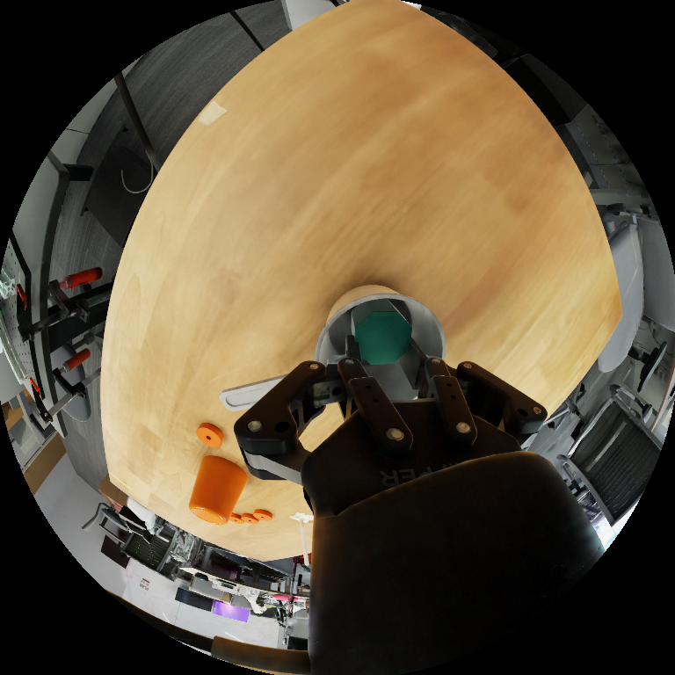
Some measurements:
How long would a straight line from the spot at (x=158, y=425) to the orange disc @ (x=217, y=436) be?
That's roughly 11.7 cm.
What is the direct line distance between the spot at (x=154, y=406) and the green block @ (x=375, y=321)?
Estimated: 30.8 cm.
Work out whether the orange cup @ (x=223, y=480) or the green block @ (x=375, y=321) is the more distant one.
The orange cup is further away.
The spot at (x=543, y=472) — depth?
3.0 cm, roughly.
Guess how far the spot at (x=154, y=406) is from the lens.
It's 24.4 cm away.
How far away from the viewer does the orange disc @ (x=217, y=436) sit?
Around 24.5 cm.
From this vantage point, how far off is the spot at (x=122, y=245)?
69.6 cm, roughly.
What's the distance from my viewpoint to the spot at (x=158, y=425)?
Depth: 26.0 cm.
